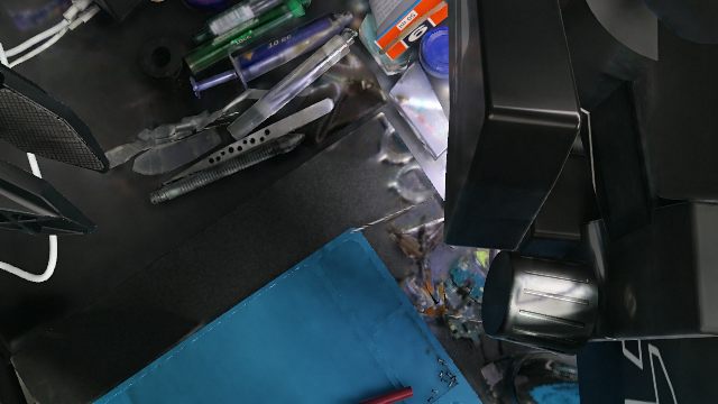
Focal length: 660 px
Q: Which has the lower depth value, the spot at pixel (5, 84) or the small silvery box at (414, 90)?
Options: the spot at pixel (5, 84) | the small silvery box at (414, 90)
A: the spot at pixel (5, 84)
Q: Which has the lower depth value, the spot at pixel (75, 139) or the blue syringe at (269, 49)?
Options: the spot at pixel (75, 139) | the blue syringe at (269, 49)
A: the spot at pixel (75, 139)
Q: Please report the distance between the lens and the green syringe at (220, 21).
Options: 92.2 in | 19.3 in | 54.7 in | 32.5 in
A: 19.3 in
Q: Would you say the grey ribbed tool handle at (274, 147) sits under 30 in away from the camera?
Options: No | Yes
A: Yes
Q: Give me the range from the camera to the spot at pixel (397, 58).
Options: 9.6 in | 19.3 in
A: 19.3 in
